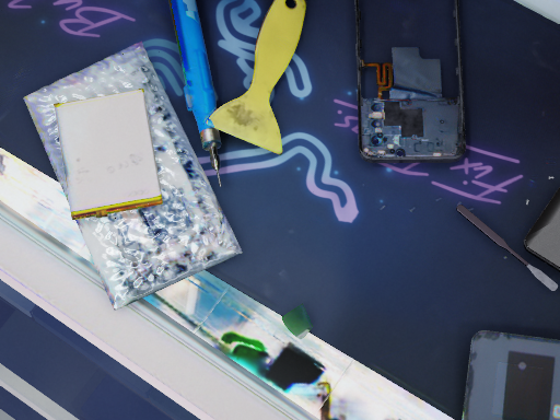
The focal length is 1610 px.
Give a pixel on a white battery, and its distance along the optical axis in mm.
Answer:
[92, 139], 1136 mm

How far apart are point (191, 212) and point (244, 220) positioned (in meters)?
0.04

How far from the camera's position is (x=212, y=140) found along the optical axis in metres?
1.13

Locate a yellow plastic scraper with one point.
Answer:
(273, 53)

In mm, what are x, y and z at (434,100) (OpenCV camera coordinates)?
(111, -79, 1154)

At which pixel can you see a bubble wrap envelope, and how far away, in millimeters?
[184, 229], 1116 millimeters

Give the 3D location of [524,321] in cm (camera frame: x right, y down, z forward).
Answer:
(16.7, 7.6, 109.8)

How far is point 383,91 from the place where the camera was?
1.16 metres

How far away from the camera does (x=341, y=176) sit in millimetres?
1138

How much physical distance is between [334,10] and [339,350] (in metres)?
0.26

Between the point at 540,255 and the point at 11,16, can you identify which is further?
the point at 11,16

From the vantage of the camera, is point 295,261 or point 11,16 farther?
point 11,16

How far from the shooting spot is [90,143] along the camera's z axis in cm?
113.4

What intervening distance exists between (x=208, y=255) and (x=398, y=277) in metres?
0.13

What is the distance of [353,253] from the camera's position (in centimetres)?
111.7

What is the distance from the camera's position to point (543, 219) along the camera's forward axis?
3.656 feet

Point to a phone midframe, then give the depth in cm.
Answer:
(403, 114), 115.1 cm

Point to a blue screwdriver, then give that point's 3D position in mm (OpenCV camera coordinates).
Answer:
(198, 66), at (-58, -102, 1148)

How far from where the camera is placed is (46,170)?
1142 mm

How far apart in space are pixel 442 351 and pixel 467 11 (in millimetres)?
261

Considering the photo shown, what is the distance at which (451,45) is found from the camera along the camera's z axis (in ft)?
3.85
